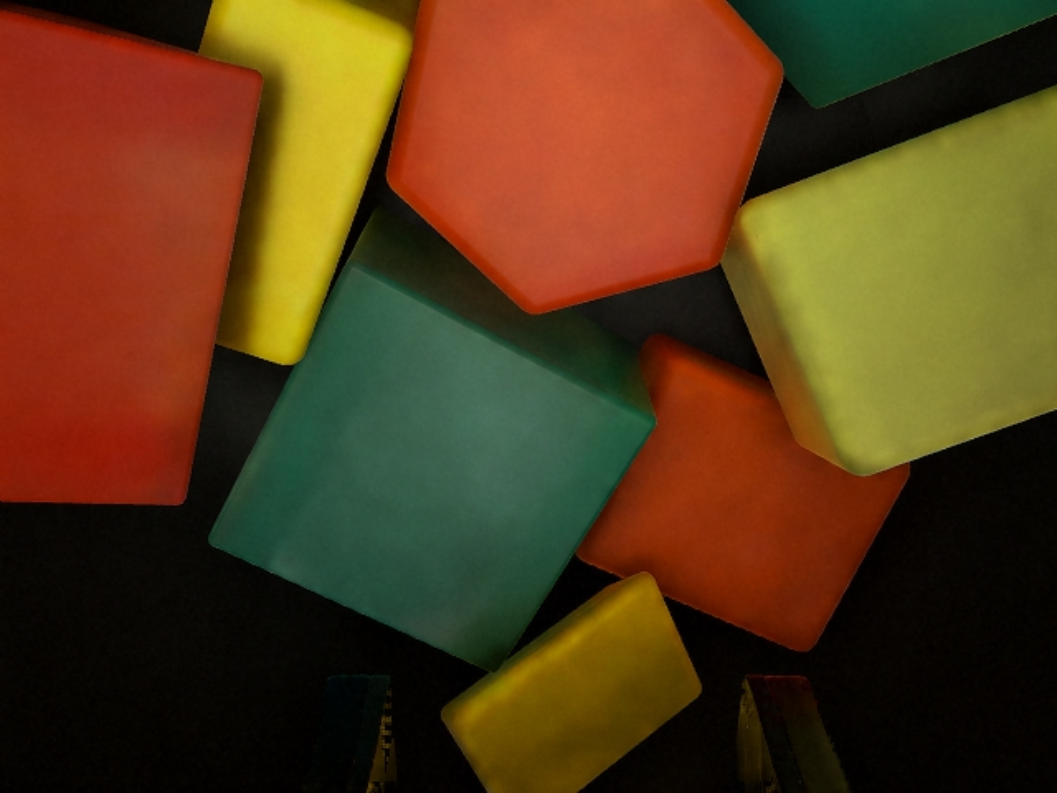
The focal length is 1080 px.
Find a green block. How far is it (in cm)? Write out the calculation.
Location: (497, 432)
Opposite edges: (290, 373), (591, 525)
Span in the image = sqrt((591 - 290)^2 + (525 - 373)^2) = 337 px
Real span: about 3.8 cm
Depth = focal length * real span / span in the image = 1080 * 3.8 / 337 = 12.2 cm
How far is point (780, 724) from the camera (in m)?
0.109
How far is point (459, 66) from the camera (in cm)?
10.2
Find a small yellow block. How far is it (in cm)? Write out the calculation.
Location: (537, 693)
Opposite edges: (475, 774), (675, 627)
Span in the image = sqrt((675 - 475)^2 + (774 - 627)^2) = 248 px
Real span: about 2.8 cm
Depth = focal length * real span / span in the image = 1080 * 2.8 / 248 = 12.2 cm
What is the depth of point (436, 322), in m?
0.115
